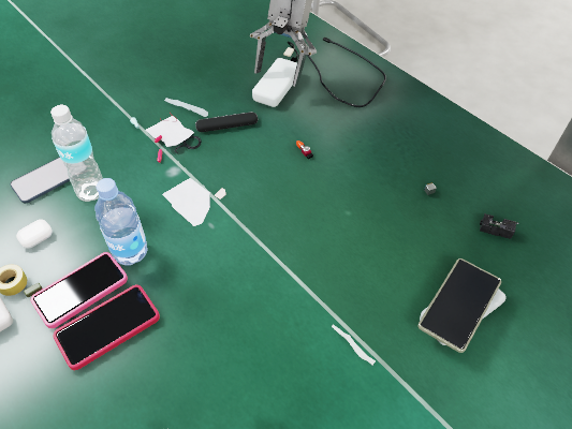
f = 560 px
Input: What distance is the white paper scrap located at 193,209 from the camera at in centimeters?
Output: Around 111.6 cm.
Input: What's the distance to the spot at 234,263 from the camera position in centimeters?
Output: Around 104.3 cm.
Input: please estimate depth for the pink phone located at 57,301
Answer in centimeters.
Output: Around 96.8 cm.
